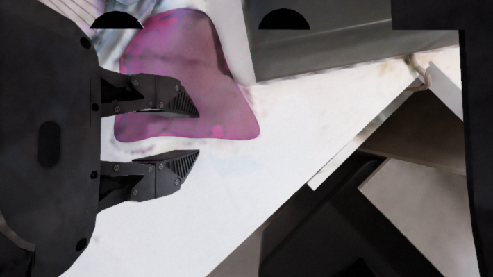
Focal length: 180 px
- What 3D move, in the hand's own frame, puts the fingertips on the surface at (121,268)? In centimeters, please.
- Left by 7.7 cm, down by 15.2 cm and forward by 1.0 cm
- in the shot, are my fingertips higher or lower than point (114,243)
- Higher
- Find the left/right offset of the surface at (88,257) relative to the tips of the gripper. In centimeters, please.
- Left by 11.5 cm
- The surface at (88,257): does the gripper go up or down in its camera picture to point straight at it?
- Down
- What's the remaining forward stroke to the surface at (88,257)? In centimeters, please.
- Around 0.9 cm
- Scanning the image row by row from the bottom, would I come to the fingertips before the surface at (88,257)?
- No
